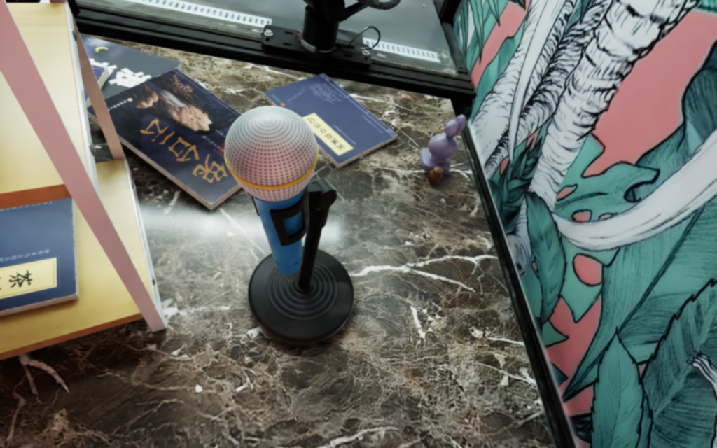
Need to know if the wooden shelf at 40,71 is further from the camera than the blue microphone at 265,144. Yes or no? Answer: Yes
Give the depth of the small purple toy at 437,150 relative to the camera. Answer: 57.4 cm
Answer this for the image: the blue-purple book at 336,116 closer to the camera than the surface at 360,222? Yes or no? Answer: No
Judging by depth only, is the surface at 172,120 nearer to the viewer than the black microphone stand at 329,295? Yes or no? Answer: No
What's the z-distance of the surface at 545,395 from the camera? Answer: 47.9 cm
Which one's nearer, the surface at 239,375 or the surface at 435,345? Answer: The surface at 239,375
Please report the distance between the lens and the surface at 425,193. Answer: 57.5 cm
